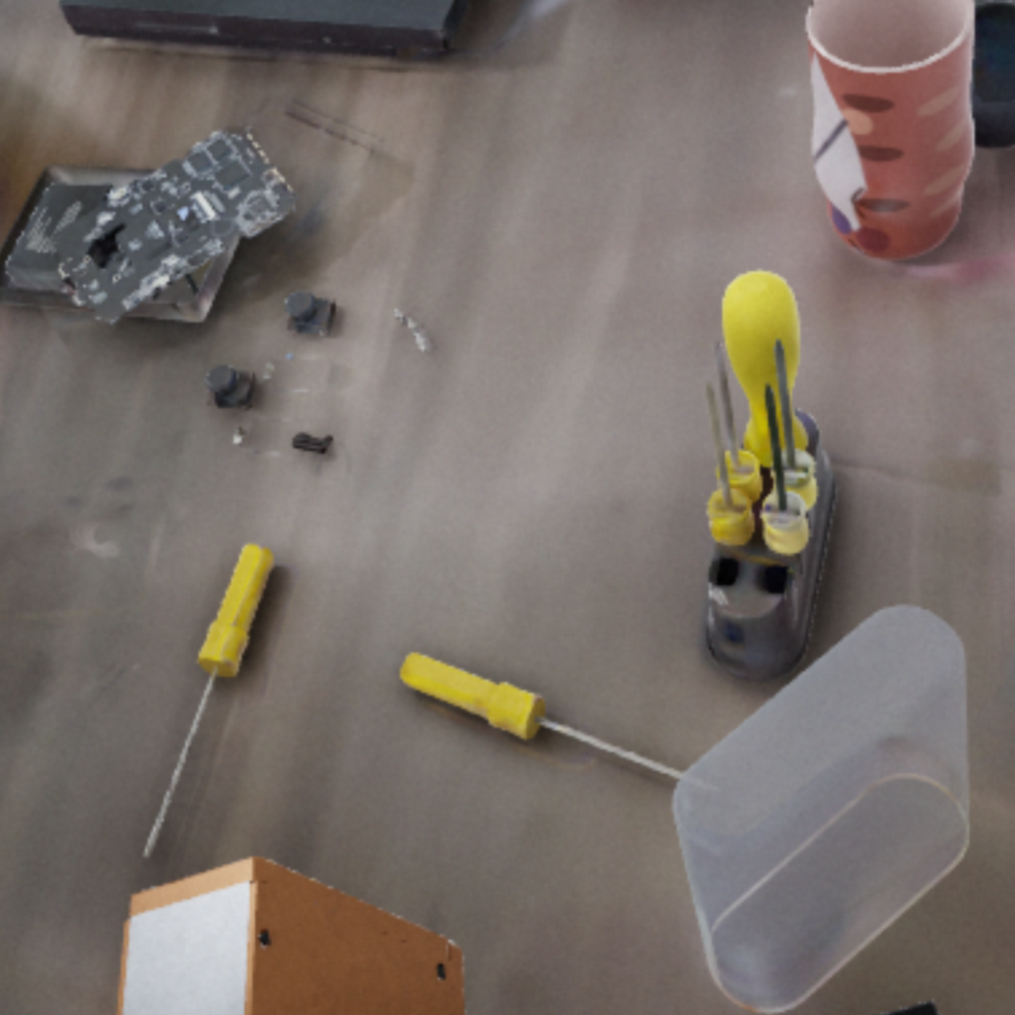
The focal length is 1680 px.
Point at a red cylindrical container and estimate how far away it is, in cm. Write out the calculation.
Location: (919, 73)
Opposite edges: (816, 111), (972, 111)
Apparent size = 972 - 816 = 156 px
Real size ~ 6.0 cm
Depth = focal length * real size / apparent size = 1680 * 6.0 / 156 = 64.6 cm
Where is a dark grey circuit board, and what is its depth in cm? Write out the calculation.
Location: (157, 210)
Opposite edges: (70, 281), (268, 161)
Apparent size = sqrt((268 - 70)**2 + (281 - 161)**2) = 232 px
Real size ~ 11.4 cm
Depth = focal length * real size / apparent size = 1680 * 11.4 / 232 = 82.6 cm
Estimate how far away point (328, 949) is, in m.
0.406
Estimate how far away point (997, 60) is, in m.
0.735
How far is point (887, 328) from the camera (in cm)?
71.7
